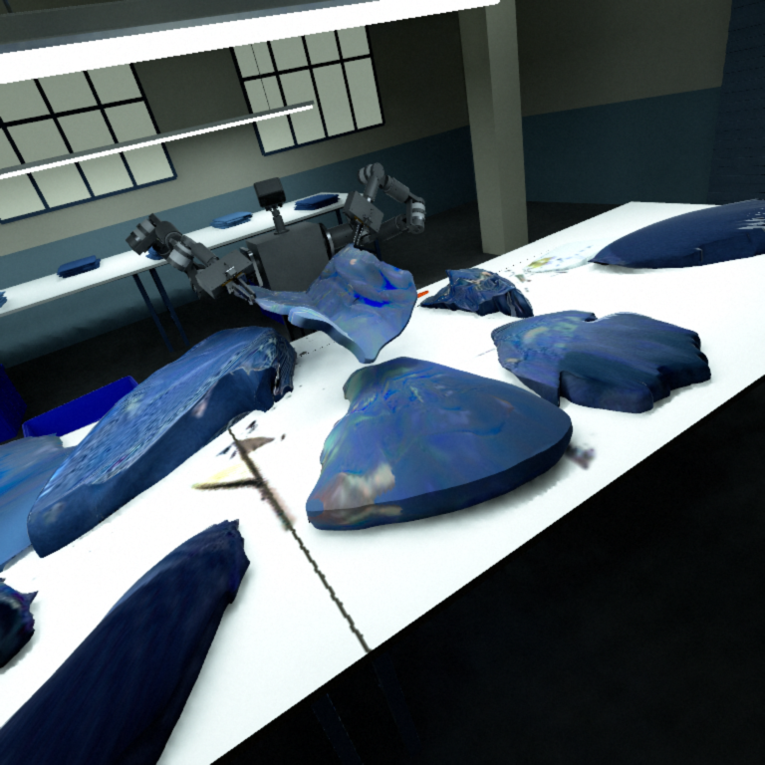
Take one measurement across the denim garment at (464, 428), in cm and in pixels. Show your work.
Physical size ~ 58.7 cm
Endpoints: (320, 452), (565, 413)
Size in the image = sqrt((565 - 320)**2 + (452 - 413)**2) = 248 px
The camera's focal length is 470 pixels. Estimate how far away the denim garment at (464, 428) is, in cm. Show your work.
Distance = focal length * physical size / size in the image = 470 * 58.7 / 248 = 111.2 cm
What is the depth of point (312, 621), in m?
0.804
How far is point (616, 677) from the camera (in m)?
1.390
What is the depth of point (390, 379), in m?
1.388
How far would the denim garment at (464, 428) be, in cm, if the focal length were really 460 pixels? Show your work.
Distance = focal length * physical size / size in the image = 460 * 58.7 / 248 = 108.9 cm
